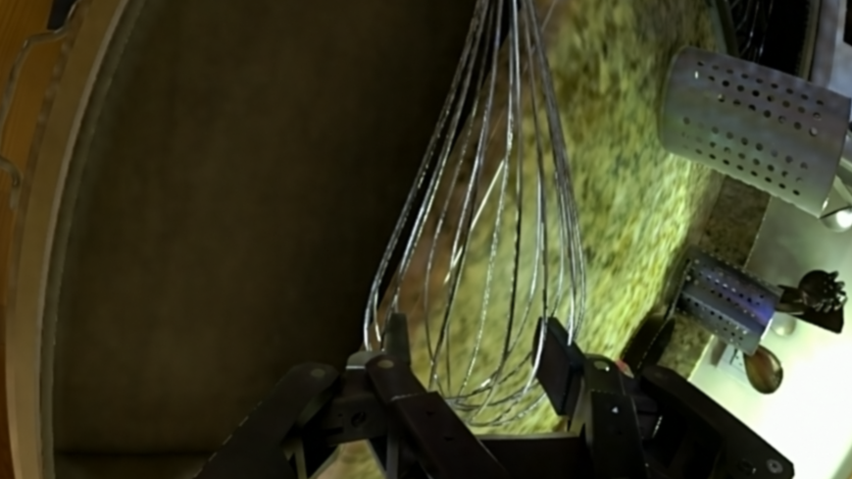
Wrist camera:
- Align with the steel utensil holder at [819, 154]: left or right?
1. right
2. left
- 1
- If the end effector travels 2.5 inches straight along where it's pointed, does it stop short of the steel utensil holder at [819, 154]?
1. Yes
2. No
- 1
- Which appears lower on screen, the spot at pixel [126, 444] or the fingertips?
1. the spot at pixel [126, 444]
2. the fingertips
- 1
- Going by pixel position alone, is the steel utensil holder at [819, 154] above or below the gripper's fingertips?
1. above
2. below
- 1
